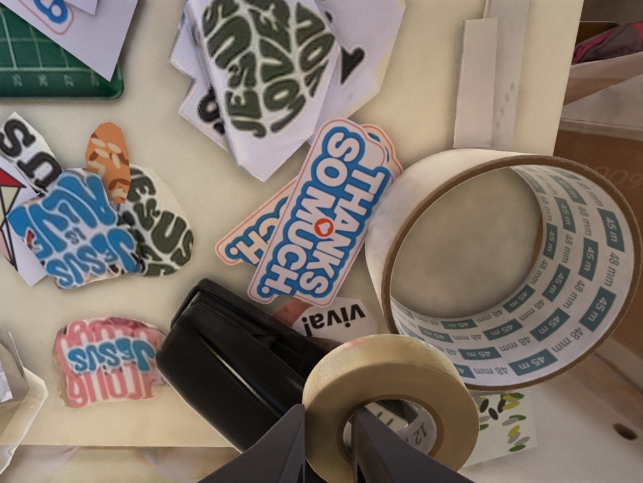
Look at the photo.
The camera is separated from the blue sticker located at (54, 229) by 15 cm.
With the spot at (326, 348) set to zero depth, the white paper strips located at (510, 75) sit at -4 cm.
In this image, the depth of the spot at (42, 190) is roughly 14 cm.
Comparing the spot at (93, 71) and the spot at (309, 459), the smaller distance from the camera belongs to the spot at (309, 459).
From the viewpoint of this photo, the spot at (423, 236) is 15 cm away.
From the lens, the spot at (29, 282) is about 16 cm away.
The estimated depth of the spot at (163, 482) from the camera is 19 cm.
